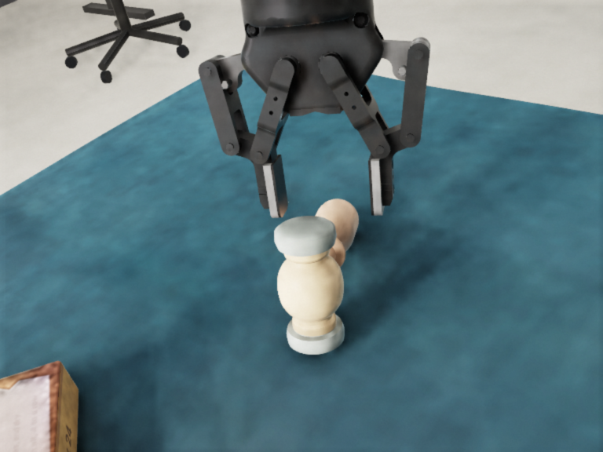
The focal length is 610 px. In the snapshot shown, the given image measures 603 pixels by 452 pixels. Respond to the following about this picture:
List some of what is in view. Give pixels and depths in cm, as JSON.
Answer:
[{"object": "mallet", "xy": [320, 271], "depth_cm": 32.0}]

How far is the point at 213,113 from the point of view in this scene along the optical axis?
0.374m

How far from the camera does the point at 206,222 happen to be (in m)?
0.469

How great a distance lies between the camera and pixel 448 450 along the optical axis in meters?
0.288

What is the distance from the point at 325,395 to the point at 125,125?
1.349 ft

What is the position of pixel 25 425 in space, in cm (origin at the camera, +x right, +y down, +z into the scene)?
(-14.0, 10.2, 30.9)

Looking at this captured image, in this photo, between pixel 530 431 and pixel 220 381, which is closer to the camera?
pixel 530 431

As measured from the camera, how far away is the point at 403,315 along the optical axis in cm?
36.0

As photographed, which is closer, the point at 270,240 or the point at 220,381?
the point at 220,381

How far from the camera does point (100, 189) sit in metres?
0.537

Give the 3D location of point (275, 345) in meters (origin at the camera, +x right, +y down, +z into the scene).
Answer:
(-0.016, 0.071, 0.359)

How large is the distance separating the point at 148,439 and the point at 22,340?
0.134 metres

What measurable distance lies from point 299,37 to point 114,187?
0.262 meters

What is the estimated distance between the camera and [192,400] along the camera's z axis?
33.8 centimetres

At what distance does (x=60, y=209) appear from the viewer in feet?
1.710

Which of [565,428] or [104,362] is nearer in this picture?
[565,428]

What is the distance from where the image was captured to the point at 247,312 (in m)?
0.384

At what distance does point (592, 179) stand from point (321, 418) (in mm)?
263
